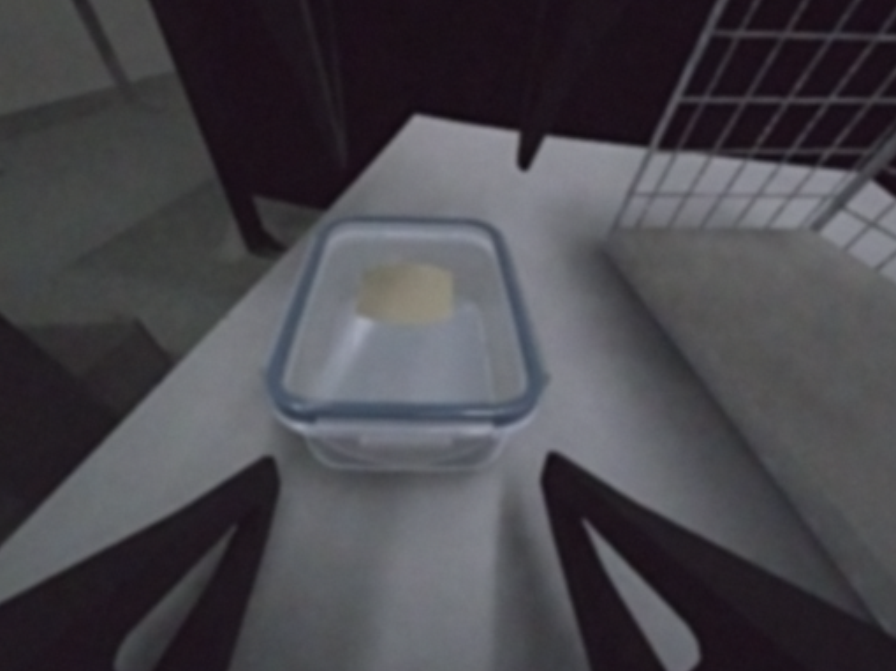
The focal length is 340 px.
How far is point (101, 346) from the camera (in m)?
0.540
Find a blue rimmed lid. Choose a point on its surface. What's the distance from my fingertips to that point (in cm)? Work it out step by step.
Where the fingertips would meet: at (409, 475), depth ≈ 11.4 cm
Blue rimmed lid: at (358, 370), depth ≈ 10.7 cm
Forward = object depth - fingertip depth = 10.7 - 11.4 = -0.7 cm
Right of the fingertips ≈ -1.6 cm
Down from the fingertips ≈ -3.2 cm
Distance = sqrt(forward^2 + right^2 + down^2) = sqrt((-0.7)^2 + (-1.6)^2 + (-3.2)^2) = 3.6 cm
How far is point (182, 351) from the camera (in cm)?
103.7
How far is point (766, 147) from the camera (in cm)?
83.6
